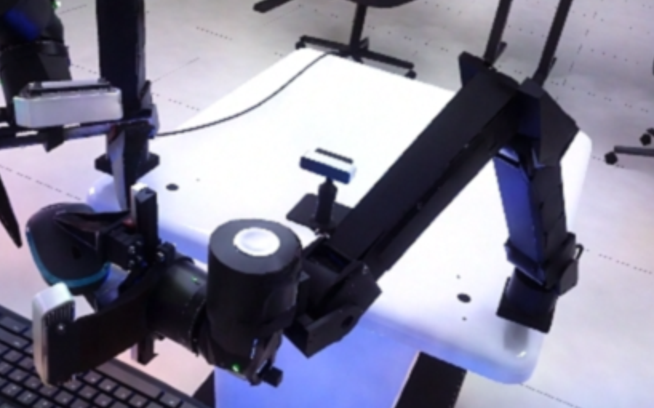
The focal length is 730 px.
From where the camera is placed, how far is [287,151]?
4.159 ft

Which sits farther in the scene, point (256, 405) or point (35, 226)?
point (256, 405)

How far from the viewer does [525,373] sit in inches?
36.47

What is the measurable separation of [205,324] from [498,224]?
0.748 metres

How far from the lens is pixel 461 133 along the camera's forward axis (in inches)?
22.83

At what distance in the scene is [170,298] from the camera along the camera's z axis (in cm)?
52.7

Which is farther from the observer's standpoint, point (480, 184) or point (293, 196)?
point (480, 184)

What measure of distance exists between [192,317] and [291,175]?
27.45 inches

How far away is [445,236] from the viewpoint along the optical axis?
1119mm

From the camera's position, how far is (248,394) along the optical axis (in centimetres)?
134.2

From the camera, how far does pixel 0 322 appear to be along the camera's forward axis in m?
0.823

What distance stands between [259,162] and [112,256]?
69.9cm

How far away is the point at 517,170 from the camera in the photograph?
682 millimetres

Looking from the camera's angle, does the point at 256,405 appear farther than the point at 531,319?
Yes

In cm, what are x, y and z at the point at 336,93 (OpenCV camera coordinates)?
(2.0, -22.8, 150.1)

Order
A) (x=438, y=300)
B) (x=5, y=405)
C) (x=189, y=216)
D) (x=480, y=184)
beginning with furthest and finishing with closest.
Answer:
(x=480, y=184) > (x=189, y=216) > (x=438, y=300) > (x=5, y=405)

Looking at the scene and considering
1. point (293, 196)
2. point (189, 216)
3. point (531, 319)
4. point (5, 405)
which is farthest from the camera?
point (293, 196)

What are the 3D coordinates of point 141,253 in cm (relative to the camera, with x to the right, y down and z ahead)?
(-13.7, 3.7, 54.0)

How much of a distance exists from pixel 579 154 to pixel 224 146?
70.2 cm

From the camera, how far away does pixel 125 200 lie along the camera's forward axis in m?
0.620

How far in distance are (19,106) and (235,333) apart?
0.222 metres

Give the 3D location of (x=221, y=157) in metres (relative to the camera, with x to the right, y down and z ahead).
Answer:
(-0.176, -0.077, 1.216)

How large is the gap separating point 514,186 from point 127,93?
0.533 meters
